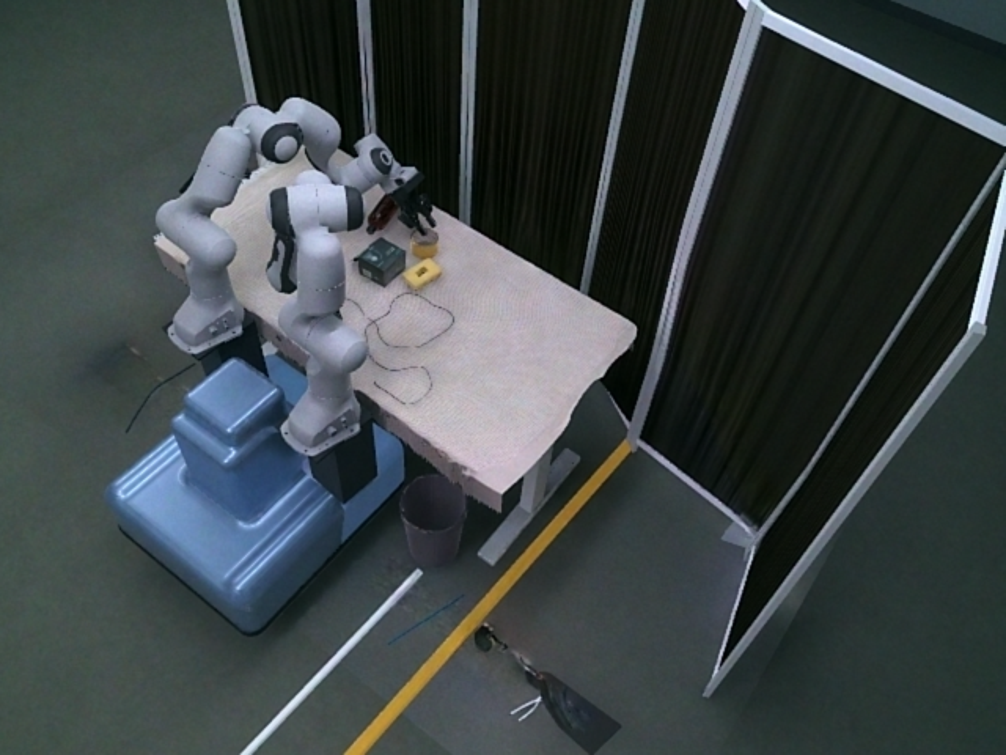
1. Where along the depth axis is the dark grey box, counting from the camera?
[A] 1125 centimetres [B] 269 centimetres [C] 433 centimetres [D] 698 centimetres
B
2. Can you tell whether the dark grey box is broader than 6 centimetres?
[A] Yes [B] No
A
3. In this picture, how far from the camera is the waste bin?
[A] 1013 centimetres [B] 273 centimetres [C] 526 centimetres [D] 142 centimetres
B
